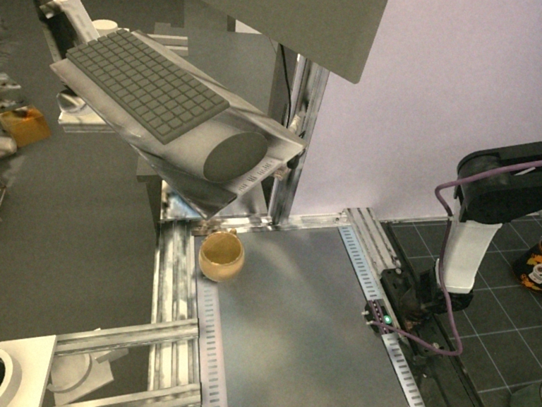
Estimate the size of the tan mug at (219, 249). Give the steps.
True size ≈ 10.8 cm
Edge pixels: (215, 232), (227, 281)
Size in pixels = √((227 − 215)² + (281 − 232)²) = 50 px
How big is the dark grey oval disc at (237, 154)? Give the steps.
True size ≈ 9.6 cm
Edge pixels: (203, 172), (266, 140)
Size in pixels = √((266 − 203)² + (172 − 140)²) = 71 px
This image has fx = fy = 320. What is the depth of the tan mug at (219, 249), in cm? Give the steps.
Depth = focal length × true size ÷ size in pixels = 320 × 10.8 ÷ 50 = 69.1 cm
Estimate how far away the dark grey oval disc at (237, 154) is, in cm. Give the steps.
Depth = focal length × true size ÷ size in pixels = 320 × 9.6 ÷ 71 = 43.3 cm
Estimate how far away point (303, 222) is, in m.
0.887
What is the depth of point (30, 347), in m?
0.546
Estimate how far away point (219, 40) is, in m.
1.577
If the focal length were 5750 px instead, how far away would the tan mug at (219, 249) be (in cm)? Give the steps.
Depth = focal length × true size ÷ size in pixels = 5750 × 10.8 ÷ 50 = 1242.0 cm
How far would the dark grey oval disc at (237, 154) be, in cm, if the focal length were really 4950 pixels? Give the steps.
Depth = focal length × true size ÷ size in pixels = 4950 × 9.6 ÷ 71 = 669.3 cm
